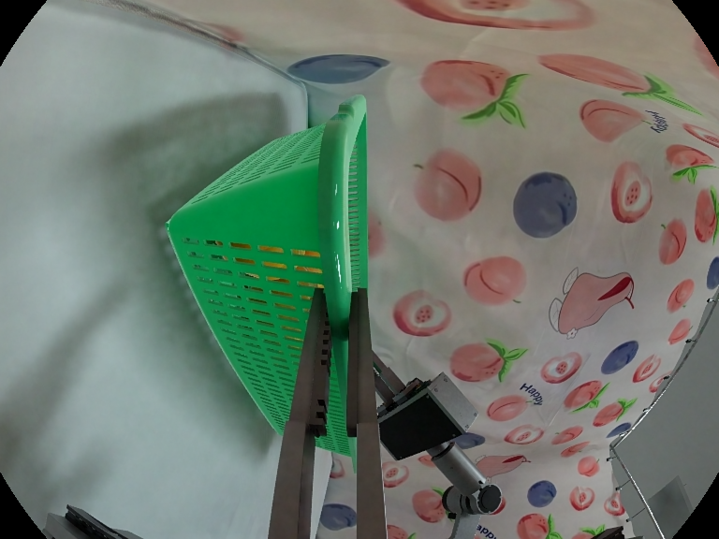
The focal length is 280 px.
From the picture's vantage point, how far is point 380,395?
1.269ft

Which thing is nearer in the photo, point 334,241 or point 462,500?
point 334,241

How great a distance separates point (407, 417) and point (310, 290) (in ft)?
1.007

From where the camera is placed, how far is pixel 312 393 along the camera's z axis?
3.07 inches

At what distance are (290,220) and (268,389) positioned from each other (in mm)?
152

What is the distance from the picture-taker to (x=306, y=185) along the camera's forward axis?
0.098m

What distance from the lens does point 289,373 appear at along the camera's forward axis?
0.565 ft

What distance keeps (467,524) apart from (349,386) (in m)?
0.439

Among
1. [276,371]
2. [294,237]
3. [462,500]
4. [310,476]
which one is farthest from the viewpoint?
[462,500]

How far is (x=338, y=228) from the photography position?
0.079 metres

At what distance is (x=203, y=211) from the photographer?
4.48 inches

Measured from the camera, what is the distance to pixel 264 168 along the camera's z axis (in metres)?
0.131

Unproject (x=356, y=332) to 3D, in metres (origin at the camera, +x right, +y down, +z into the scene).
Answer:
(-0.001, 0.022, 0.096)

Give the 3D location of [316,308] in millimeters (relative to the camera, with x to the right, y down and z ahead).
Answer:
(-16, 14, 104)

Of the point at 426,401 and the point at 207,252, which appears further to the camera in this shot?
the point at 426,401

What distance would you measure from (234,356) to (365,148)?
0.243m

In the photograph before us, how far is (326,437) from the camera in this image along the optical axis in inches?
9.28

